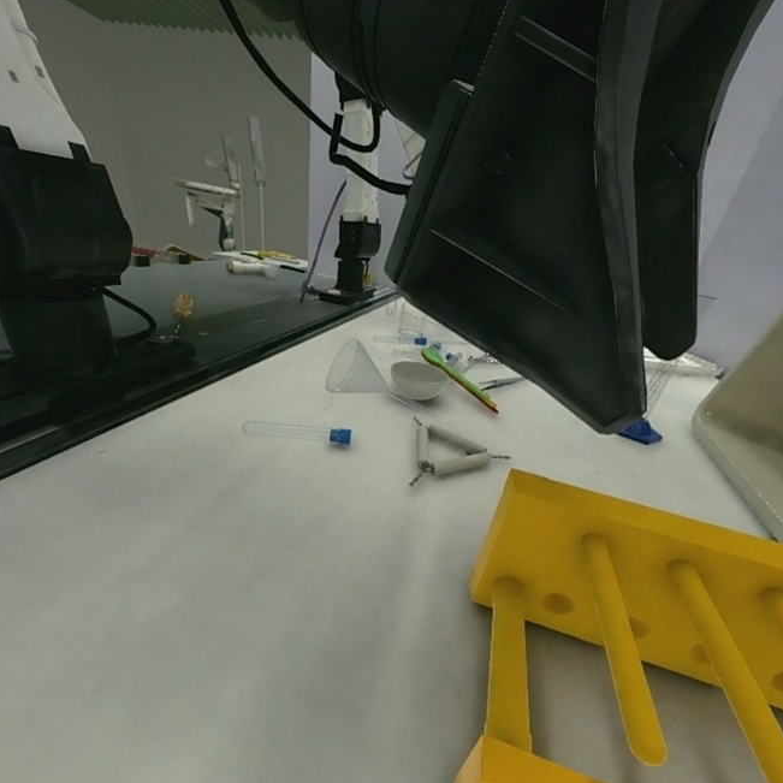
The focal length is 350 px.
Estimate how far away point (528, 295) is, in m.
0.103
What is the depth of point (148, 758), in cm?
11.3
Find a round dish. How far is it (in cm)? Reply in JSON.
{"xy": [429, 378], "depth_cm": 41.4}
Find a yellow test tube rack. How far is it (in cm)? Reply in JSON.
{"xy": [743, 612], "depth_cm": 13.7}
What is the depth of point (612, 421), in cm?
10.1
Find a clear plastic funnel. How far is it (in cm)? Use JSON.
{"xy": [351, 378], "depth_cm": 33.9}
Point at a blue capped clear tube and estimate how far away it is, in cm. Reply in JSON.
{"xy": [307, 432], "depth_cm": 27.8}
